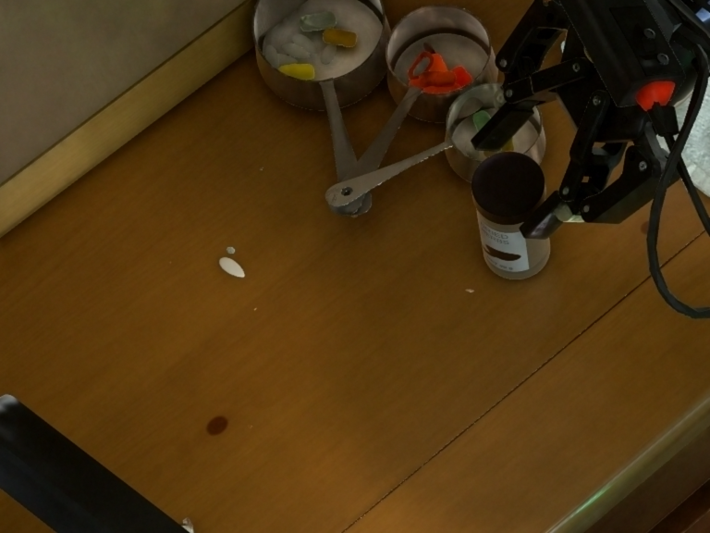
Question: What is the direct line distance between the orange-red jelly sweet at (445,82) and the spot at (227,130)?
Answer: About 0.15m.

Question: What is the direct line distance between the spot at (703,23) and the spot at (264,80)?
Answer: About 0.38m.

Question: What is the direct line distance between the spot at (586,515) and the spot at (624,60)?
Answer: About 0.32m.

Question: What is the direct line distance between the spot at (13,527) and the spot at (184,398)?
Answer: About 0.13m.

